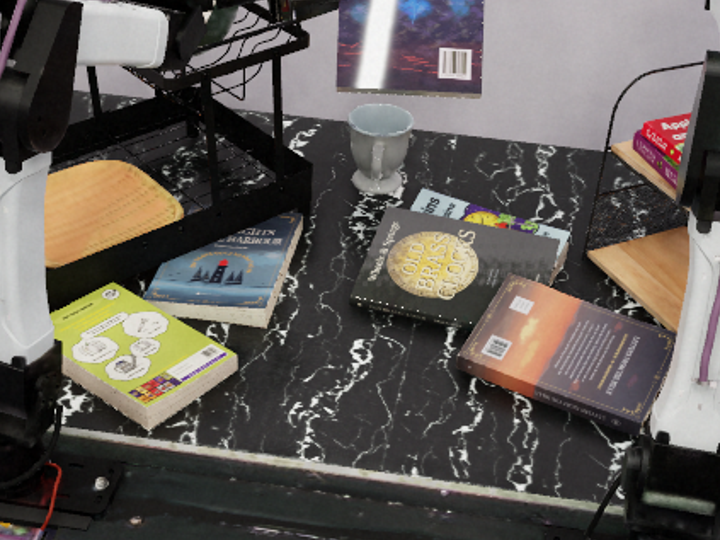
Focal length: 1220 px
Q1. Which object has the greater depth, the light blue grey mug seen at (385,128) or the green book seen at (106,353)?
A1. the light blue grey mug

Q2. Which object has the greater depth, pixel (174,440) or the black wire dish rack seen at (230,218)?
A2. the black wire dish rack seen at (230,218)

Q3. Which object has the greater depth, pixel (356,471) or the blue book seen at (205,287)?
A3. the blue book seen at (205,287)

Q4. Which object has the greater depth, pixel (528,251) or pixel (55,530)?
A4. pixel (528,251)

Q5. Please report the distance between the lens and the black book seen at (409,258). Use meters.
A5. 1.45 m

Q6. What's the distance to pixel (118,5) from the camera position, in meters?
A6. 1.12 m

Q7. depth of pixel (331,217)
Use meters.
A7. 1.58 m

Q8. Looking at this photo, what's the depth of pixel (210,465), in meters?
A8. 1.22 m

